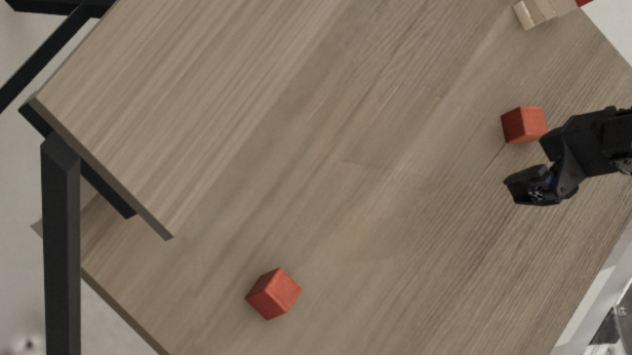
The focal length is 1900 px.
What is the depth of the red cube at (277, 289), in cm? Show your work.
True span ≈ 4.1 cm
Edges: (257, 310), (290, 277)
Span in the image = √((290 − 257)² + (310 − 277)²) = 47 px
Depth = focal length × true span / span in the image = 1900 × 4.1 / 47 = 165.7 cm
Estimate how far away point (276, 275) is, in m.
1.61
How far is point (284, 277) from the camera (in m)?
1.61
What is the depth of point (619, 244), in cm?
220.6
